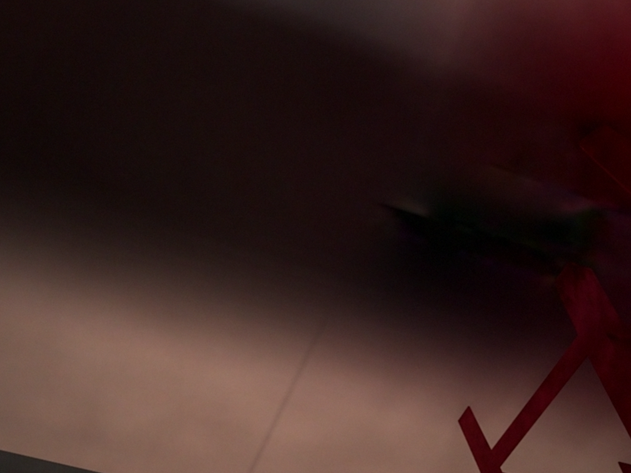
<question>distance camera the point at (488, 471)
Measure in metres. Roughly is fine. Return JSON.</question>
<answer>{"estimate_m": 1.15}</answer>
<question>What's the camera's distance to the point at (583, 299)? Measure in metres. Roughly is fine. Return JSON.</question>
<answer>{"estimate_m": 1.05}</answer>
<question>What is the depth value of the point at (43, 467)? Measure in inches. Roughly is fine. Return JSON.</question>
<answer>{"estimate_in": 41}</answer>
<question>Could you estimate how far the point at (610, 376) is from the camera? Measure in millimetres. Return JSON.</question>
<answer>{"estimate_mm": 959}</answer>
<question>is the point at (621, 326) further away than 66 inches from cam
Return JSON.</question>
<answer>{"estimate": false}</answer>
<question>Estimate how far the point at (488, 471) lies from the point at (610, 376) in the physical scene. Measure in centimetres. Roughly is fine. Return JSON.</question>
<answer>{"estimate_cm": 29}</answer>
